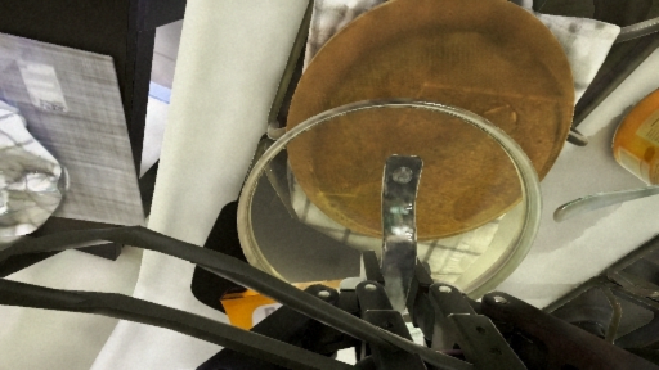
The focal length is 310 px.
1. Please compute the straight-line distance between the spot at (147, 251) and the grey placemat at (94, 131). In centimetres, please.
23.5
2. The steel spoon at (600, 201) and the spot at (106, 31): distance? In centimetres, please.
50.9
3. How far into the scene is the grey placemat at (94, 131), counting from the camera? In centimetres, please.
44.4
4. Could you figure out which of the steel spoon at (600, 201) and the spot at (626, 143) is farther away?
spot at (626, 143)
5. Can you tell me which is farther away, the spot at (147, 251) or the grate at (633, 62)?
spot at (147, 251)
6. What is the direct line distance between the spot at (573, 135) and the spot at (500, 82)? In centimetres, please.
8.0
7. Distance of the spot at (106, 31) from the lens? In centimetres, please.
37.2
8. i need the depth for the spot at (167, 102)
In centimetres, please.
110.9
